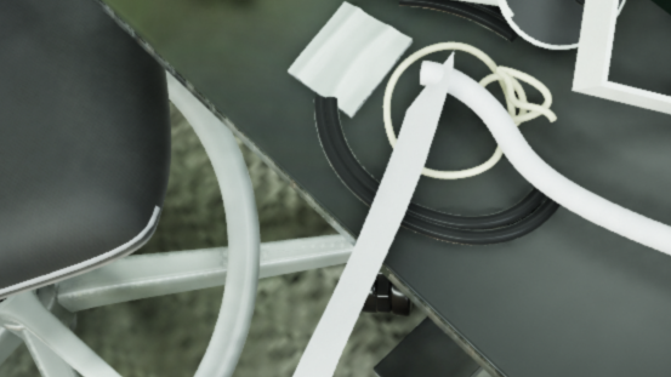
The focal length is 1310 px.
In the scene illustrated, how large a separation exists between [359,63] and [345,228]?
67mm

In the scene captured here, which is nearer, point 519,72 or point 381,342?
point 519,72

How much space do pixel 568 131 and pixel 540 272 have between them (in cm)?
5.6

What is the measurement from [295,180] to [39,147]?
0.161 m

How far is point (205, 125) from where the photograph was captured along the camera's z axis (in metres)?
1.157

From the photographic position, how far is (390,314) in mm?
1342

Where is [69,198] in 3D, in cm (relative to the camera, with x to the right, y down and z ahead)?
(-12.0, 0.4, 59.0)

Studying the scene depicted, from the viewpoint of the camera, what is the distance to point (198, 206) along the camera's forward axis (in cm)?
141.9

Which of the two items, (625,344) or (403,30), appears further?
(403,30)

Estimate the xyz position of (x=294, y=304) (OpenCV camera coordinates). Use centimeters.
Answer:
(-4.3, 12.2, 136.3)

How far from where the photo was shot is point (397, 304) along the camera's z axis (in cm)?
129.5

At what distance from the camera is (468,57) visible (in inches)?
19.81

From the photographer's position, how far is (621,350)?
0.452 metres

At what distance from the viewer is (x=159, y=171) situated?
0.620m

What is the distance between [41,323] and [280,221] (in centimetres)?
33.7

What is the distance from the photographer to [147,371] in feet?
4.472

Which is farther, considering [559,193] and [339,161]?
[339,161]
